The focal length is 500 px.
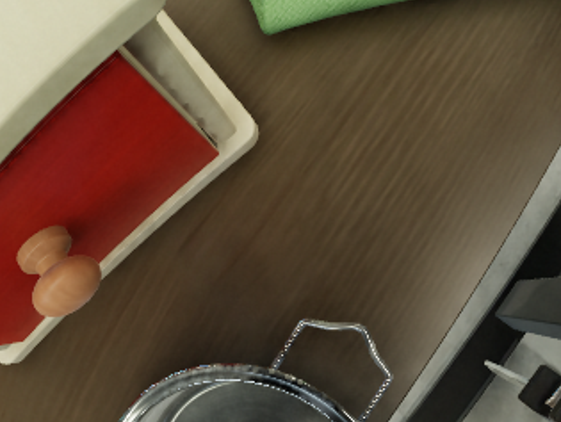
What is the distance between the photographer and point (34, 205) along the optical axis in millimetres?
122

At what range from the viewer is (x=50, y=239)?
0.13 meters

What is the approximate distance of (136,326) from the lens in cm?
18.8

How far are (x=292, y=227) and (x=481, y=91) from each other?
90 mm

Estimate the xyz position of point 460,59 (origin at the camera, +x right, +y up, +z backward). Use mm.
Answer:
(69, 61, -184)

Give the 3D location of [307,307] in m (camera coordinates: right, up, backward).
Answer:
(0.009, -0.035, -0.179)

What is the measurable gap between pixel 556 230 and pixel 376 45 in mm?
768

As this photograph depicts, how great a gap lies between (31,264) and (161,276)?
6.3 centimetres

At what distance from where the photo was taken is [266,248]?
7.27 inches

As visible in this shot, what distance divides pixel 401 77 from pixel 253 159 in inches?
2.56

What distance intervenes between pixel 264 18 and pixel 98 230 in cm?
9.9

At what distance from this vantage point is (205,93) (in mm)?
147

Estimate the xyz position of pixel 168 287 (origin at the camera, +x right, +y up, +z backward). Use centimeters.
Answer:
(-4.3, -2.9, -18.9)

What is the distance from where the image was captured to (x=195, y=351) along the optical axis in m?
0.18

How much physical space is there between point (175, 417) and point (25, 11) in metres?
0.15

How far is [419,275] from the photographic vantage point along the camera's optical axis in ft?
0.57

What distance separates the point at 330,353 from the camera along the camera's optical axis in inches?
6.89

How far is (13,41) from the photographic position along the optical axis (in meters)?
0.09
